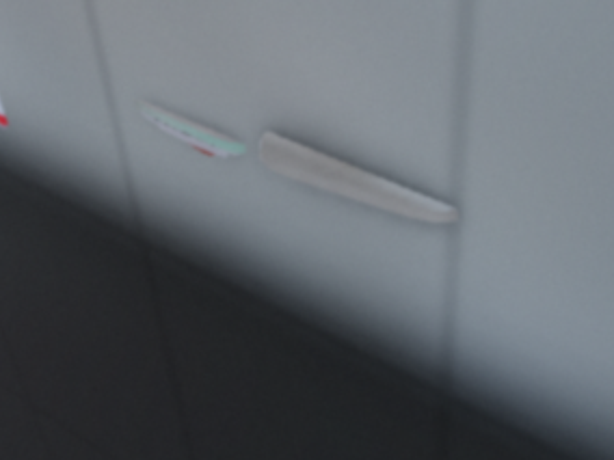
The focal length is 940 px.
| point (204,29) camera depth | 553 millimetres |
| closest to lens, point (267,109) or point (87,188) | point (267,109) |
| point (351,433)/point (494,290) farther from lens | point (351,433) |
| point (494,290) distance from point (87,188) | 363 millimetres |
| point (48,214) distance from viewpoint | 830 millimetres |
